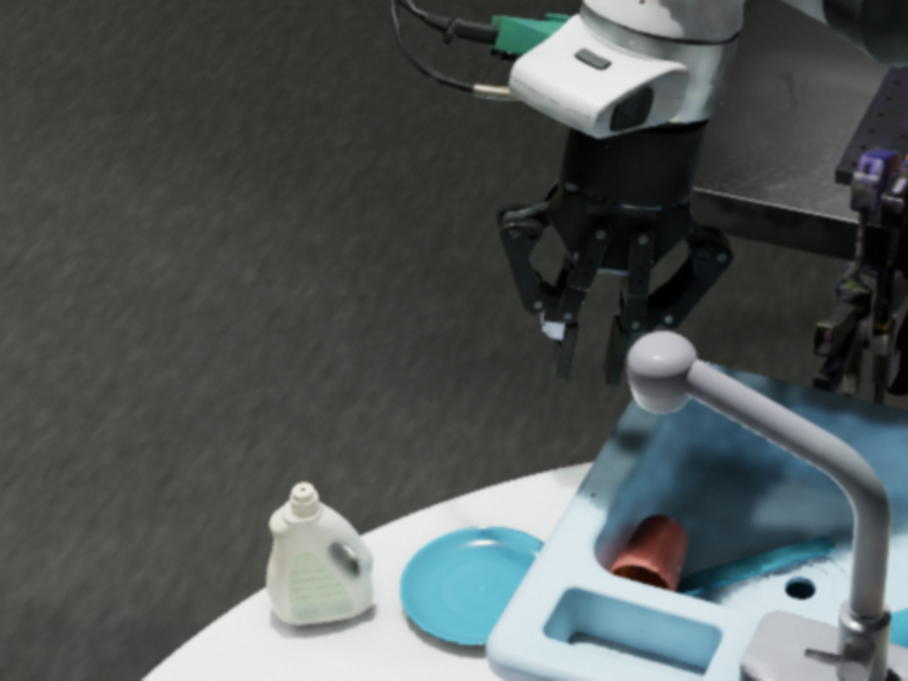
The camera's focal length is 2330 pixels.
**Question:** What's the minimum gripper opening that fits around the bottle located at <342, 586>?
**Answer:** 0.06 meters

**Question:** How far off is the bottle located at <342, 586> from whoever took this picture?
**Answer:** 1.37 meters

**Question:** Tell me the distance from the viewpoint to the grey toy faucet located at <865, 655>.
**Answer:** 1.14 meters

